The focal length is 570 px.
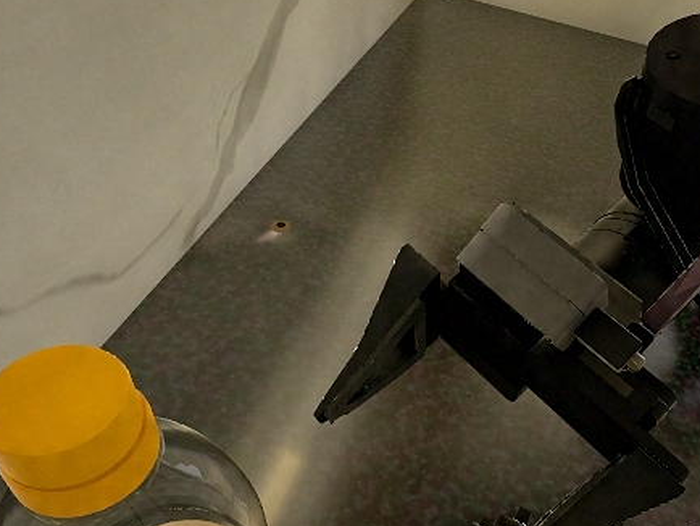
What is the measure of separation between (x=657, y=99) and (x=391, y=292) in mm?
123

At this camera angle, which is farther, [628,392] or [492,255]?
[628,392]

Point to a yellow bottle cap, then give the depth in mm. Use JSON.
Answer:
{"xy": [33, 421], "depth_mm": 120}

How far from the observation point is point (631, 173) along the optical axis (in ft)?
0.715

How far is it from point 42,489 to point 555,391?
17.5 centimetres

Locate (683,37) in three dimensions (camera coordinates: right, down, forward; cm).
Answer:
(12.3, -8.2, 20.5)

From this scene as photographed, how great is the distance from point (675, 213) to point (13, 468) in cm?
23.0

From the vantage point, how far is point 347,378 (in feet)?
0.779

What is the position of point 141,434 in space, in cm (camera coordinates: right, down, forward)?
(-4.6, 4.0, 13.3)

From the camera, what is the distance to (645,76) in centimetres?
20.3

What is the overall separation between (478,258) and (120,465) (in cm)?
10.9

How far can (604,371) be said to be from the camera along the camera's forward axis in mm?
204

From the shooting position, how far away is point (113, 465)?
12.7cm

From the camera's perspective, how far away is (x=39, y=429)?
119mm

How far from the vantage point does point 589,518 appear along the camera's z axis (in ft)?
0.613

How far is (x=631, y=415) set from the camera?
19.4 cm

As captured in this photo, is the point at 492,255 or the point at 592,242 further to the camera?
the point at 592,242
